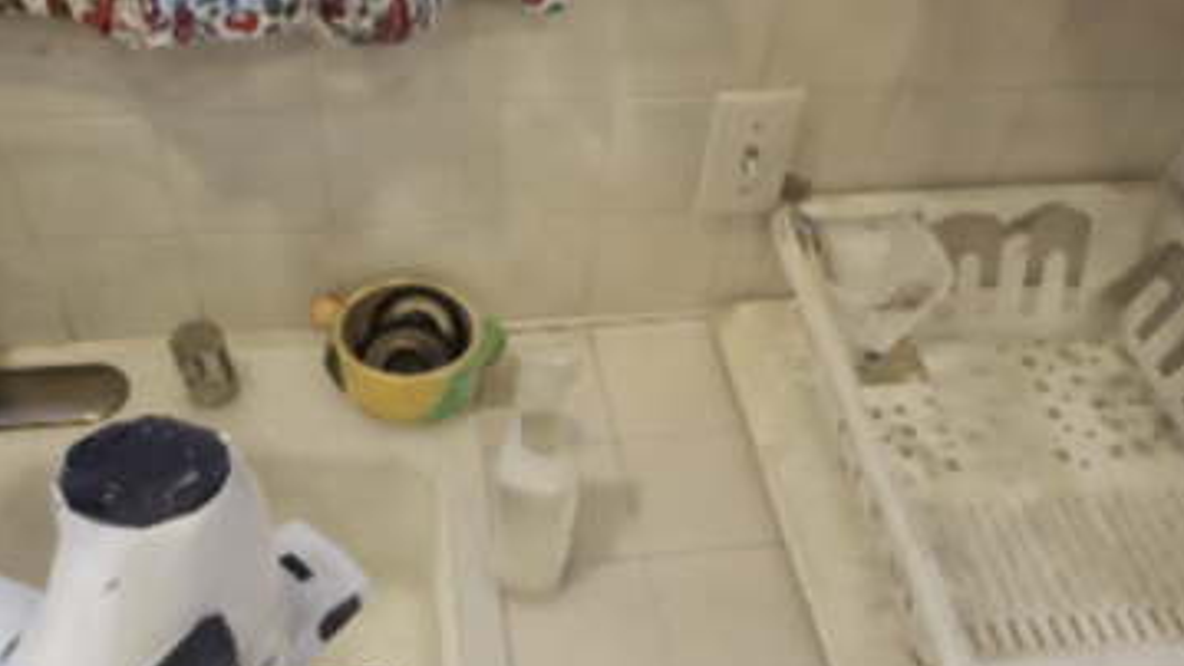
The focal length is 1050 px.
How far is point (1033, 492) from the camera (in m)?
0.810
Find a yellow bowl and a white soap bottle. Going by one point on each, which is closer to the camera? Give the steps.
Yellow bowl: at (341, 314), depth ~ 84.5 cm
White soap bottle: at (532, 535), depth ~ 70.3 cm
Depths: 70.3 < 84.5
Closer: white soap bottle
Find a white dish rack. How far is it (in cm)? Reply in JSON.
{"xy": [1070, 525], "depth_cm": 79.1}
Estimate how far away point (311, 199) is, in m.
0.812
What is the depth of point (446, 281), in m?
0.896
